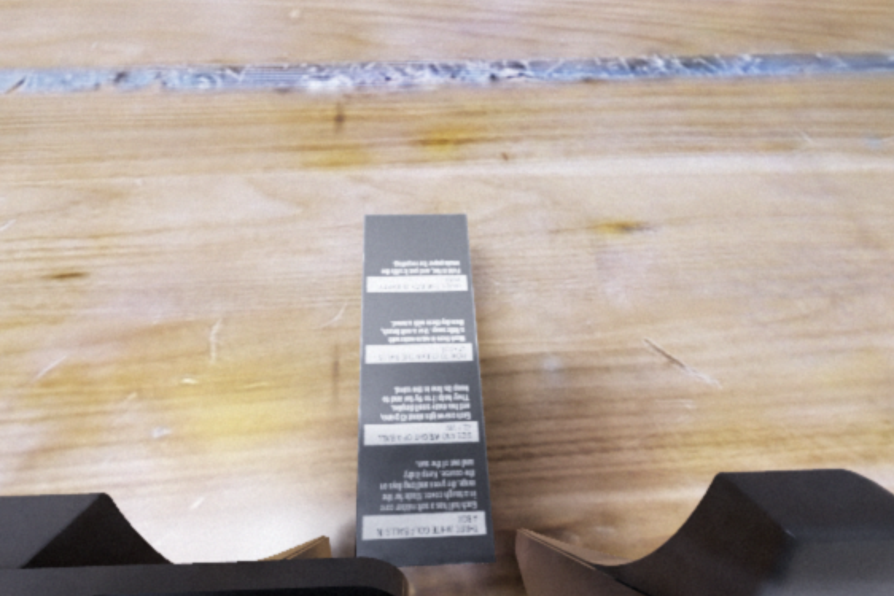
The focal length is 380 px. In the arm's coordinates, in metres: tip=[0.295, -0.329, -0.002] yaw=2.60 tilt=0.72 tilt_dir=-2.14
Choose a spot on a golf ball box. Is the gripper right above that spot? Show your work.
Golf ball box: pixel (430, 272)
Spot straight below the gripper: (423, 538)
Error right in the image ≈ 0.004 m
Error up in the image ≈ 0.099 m
Image right, in the arm's axes = (cos(yaw), sin(yaw)) = (cos(2.60), sin(2.60)) = (-0.857, 0.516)
Image up, in the arm's axes = (-sin(yaw), cos(yaw)) = (-0.516, -0.857)
Move = error right * image right + error up * image up = 0.004 * (-0.857, 0.516) + 0.099 * (-0.516, -0.857) = (-0.055, -0.083) m
New position = tip + move = (0.295, -0.329) + (-0.055, -0.083) = (0.240, -0.412) m
Length of the move = sqrt((-0.055)^2 + (-0.083)^2) = 0.100 m
Lined up (within 0.02 m)? 0.100 >= 0.02, so no
